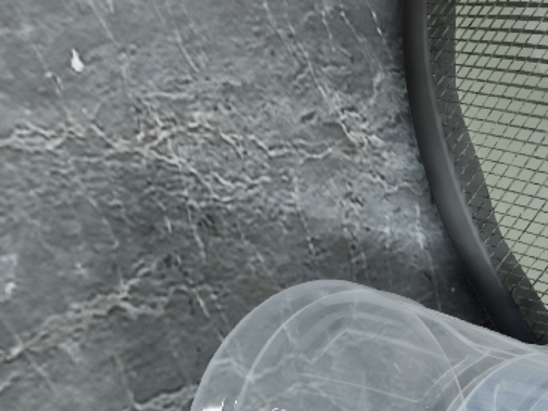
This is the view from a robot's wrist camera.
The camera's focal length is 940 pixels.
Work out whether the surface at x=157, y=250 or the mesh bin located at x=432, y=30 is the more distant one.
The mesh bin located at x=432, y=30
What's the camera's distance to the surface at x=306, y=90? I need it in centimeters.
About 23.4 centimeters
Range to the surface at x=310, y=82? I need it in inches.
About 9.3 inches
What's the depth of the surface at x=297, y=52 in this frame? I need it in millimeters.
About 236 millimeters
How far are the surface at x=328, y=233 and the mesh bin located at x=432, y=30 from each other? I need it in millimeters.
About 77 millimeters
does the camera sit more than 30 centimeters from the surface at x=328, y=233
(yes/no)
No
